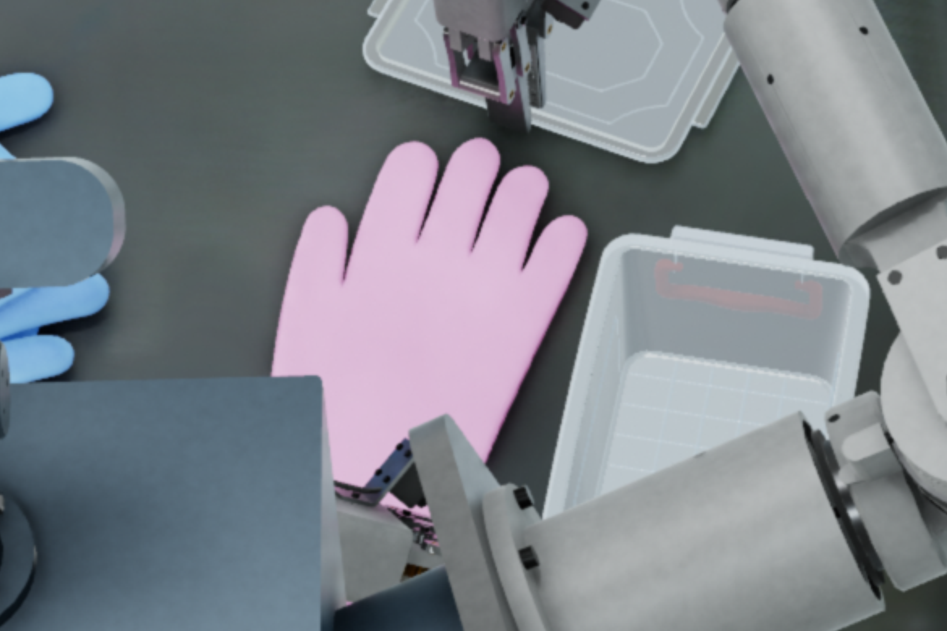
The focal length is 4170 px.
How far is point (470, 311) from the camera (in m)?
2.216
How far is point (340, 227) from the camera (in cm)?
224.5
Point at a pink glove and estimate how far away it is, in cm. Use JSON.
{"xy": [379, 334], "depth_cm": 220.9}
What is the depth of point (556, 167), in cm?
228.5
